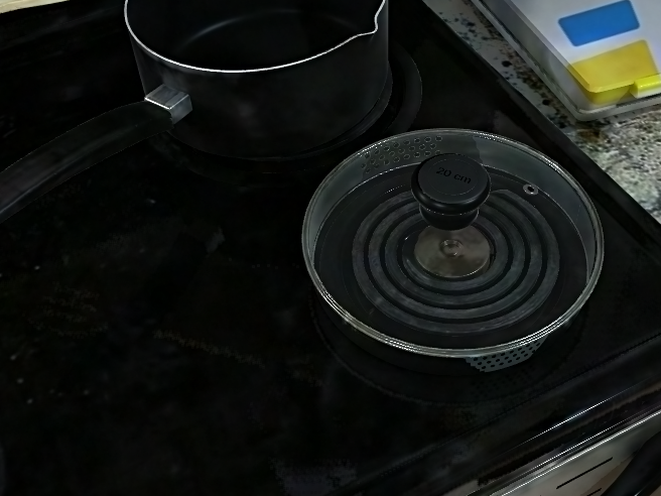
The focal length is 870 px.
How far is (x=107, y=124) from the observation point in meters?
0.598

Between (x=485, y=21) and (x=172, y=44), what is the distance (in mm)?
331

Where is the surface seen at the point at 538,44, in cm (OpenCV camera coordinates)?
(18.7, -18.2, 77.8)

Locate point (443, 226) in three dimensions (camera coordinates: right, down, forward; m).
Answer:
(0.074, -0.014, 0.570)

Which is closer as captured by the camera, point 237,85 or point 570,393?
point 570,393

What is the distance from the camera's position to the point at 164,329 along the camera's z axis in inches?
23.64

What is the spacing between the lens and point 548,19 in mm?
785

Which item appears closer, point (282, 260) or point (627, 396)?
point (627, 396)

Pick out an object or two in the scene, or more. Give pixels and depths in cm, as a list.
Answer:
- dark saucepan [302, 37]: 78.4 cm
- glass lid [430, 279]: 55.4 cm

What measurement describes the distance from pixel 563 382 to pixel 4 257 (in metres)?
0.413

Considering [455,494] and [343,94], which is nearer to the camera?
[455,494]

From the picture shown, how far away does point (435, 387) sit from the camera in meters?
0.555

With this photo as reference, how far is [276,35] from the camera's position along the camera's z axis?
2.589 ft

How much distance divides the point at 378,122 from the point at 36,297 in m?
0.330

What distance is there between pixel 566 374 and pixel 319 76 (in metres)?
0.270

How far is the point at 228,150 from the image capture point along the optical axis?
0.670 metres

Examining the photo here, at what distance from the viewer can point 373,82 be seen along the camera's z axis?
682 mm

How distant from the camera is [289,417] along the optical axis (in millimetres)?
548
